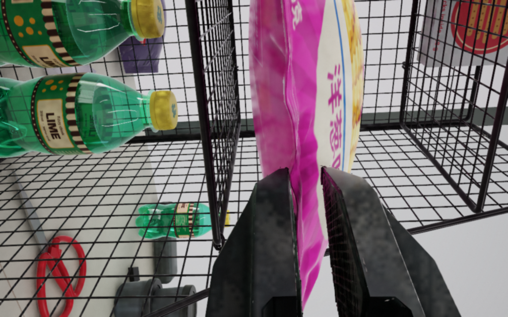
1. vertical gripper-frame offset to the black wire rack at 193,28?
I'd say 3.1 cm up.
2. Is the black wire rack at 193,28 to the gripper's left or to its right?
Left, that's it.
3. Find the left/right offset of the green soda bottle at 115,118 relative to the tips of the gripper.
My estimate is 11.7 cm to the left.
4. How much approach distance remains between the fingertips and the black wire rack at 193,28?
About 4.2 cm along the axis.
